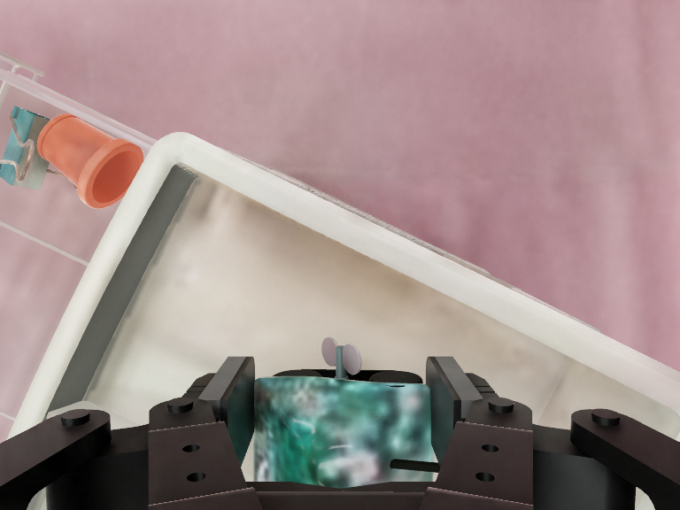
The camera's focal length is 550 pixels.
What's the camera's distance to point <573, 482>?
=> approximately 10.2 cm
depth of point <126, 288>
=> approximately 16.5 cm
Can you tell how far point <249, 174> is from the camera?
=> approximately 13.8 cm
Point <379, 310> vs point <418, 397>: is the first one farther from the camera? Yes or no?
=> yes
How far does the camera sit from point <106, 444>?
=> approximately 10.4 cm
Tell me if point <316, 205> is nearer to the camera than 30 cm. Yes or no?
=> yes
